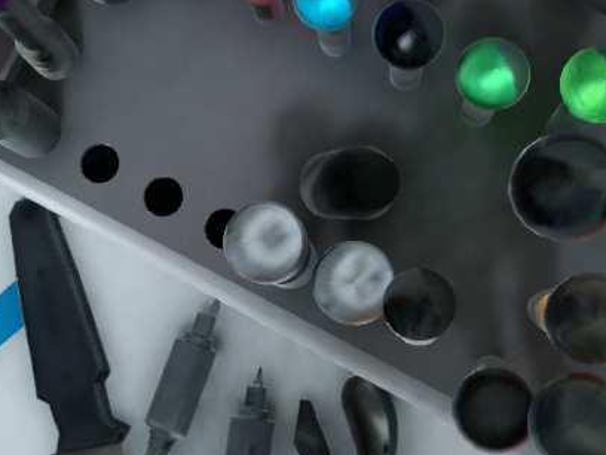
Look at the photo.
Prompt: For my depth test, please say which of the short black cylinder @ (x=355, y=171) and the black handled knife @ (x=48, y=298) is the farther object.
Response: black handled knife

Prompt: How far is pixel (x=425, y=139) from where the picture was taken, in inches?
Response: 12

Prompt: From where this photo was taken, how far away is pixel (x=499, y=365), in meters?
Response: 0.27

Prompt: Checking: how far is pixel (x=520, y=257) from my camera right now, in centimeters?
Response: 31

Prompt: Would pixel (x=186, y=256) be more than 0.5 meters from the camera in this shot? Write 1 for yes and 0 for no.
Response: 0

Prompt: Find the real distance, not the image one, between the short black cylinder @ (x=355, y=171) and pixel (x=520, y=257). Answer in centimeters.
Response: 6

